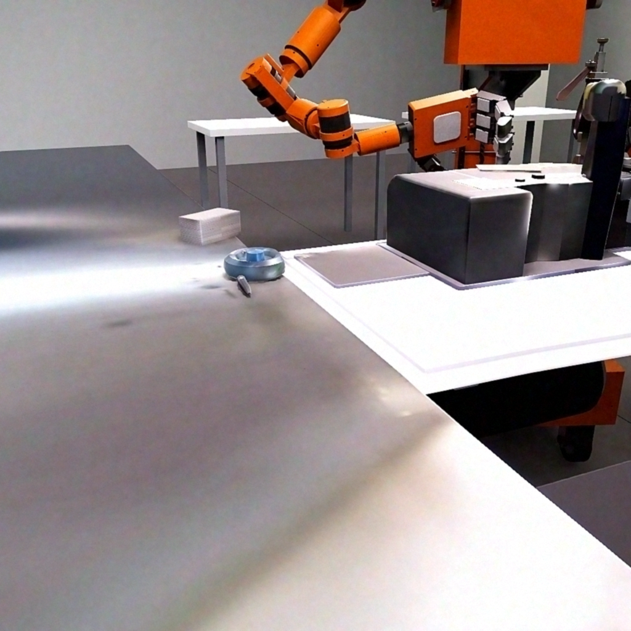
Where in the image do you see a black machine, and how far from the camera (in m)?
[580, 228], 1.133 m

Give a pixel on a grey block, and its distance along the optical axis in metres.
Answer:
[207, 228], 1.406 metres

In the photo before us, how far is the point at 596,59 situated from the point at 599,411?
0.918 metres

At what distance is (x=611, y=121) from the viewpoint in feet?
3.483

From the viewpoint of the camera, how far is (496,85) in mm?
1823

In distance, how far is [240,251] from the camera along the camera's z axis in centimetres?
123.3

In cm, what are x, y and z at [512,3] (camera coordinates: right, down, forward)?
(46.1, -73.1, 155.4)

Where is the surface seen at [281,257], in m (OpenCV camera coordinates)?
(-0.061, -0.103, 1.193)

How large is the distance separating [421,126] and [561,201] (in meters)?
0.418

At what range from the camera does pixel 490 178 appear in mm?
1145

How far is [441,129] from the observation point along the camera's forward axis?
4.675 feet

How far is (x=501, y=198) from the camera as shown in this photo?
0.997 metres

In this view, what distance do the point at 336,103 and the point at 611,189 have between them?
56.6 centimetres

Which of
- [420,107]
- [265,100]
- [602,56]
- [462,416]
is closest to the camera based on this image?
[462,416]

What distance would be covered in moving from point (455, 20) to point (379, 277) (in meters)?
0.880

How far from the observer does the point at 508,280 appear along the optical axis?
1.053 m

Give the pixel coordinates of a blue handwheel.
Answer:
(268, 262)

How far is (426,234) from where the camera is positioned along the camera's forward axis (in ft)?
3.644

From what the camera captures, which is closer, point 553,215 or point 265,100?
point 553,215

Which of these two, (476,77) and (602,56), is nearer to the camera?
(602,56)
